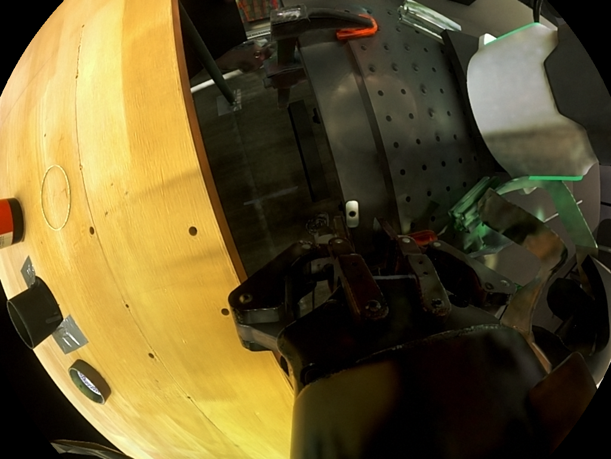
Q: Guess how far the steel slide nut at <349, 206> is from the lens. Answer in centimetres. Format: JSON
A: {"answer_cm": 20.2}
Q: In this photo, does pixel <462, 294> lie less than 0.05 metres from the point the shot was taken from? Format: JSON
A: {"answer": false}
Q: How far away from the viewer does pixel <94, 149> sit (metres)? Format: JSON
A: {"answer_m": 0.155}
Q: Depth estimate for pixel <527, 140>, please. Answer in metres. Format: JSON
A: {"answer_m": 0.118}
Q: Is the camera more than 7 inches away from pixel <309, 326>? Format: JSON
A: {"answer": false}
